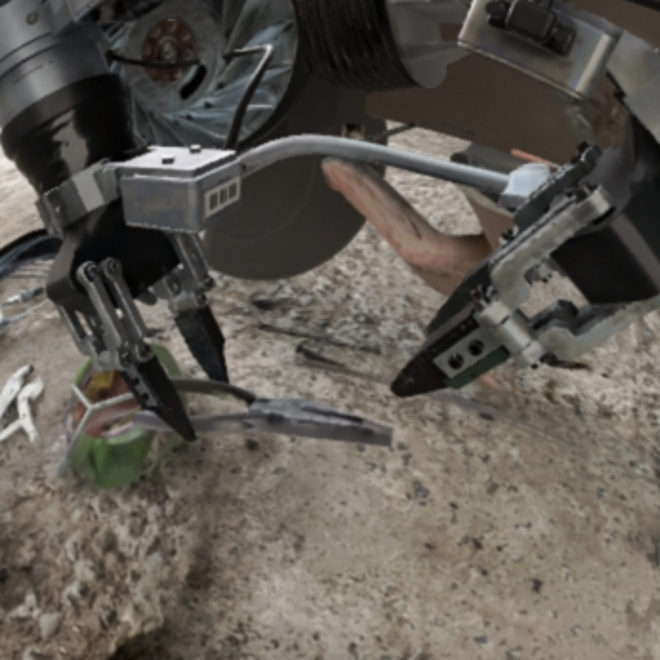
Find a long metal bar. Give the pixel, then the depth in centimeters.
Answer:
(466, 176), 28.8 centimeters

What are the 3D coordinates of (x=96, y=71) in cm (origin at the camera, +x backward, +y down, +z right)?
(-18.4, -12.8, -11.1)

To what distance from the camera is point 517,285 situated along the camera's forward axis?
4.88 inches

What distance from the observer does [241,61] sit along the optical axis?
34.0 cm

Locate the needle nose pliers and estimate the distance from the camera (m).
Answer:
(292, 414), 0.243 m

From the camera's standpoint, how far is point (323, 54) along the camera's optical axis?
1.082ft

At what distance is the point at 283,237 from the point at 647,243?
57.3 cm

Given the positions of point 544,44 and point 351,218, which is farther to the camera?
point 351,218

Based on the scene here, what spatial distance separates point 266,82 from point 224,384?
257 millimetres

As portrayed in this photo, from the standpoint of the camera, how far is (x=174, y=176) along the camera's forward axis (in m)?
0.176

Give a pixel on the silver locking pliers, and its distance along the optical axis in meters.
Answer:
[6,403], 0.491 meters

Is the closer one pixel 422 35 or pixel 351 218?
pixel 422 35

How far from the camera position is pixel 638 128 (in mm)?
108

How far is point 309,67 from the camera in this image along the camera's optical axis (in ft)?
1.135

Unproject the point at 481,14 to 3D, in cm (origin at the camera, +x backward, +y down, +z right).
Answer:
(-11.1, -9.4, 4.0)

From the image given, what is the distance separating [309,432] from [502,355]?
0.122m

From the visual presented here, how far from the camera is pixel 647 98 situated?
0.097 m

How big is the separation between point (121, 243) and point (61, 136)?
0.063 meters

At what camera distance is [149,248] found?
0.768 ft

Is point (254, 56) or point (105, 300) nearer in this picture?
point (105, 300)
